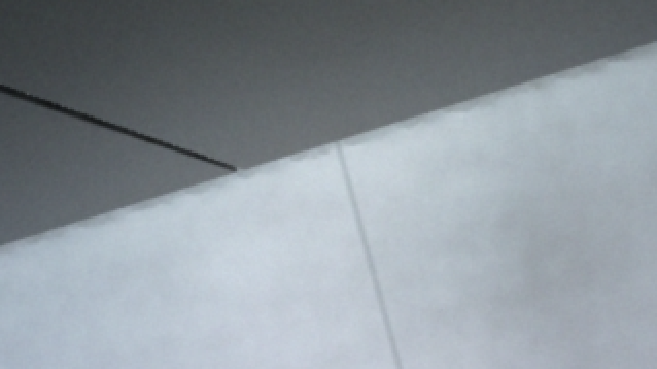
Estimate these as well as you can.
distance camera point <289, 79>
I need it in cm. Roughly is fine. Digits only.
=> 58
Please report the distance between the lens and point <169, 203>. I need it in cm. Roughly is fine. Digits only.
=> 91
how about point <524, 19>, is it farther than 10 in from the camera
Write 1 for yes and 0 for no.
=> 1
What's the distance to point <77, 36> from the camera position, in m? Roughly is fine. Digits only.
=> 0.43
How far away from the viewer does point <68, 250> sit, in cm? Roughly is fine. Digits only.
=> 93
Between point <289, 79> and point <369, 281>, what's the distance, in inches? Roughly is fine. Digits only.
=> 13
